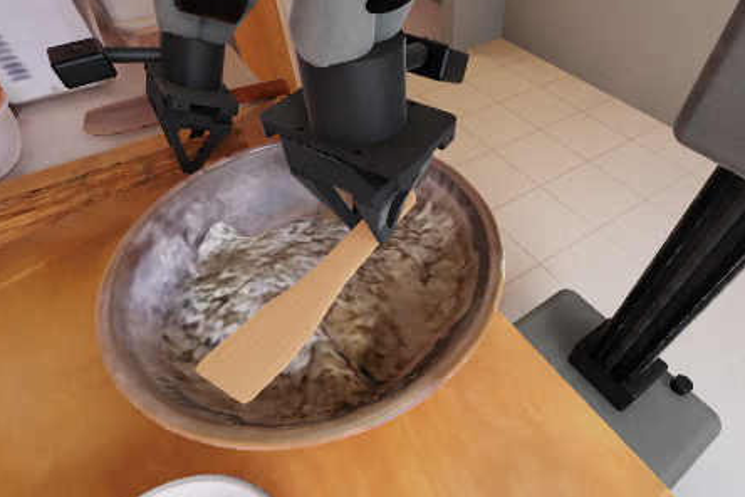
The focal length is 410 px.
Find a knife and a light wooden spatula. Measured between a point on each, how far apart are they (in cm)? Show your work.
Knife: pixel (121, 111), depth ≈ 65.0 cm
Light wooden spatula: pixel (260, 345), depth ≈ 24.6 cm
Offset in the image plane ≈ 47.9 cm
Depth offset = 65.0 − 24.6 = 40.4 cm
Total distance = √(offset in the image plane² + depth offset²) = √(47.9² + 40.4²) = 62.7 cm
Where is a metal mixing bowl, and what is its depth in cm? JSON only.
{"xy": [136, 299], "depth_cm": 31.9}
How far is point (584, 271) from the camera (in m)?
1.41
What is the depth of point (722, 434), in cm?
106.6
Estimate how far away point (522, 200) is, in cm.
164.4
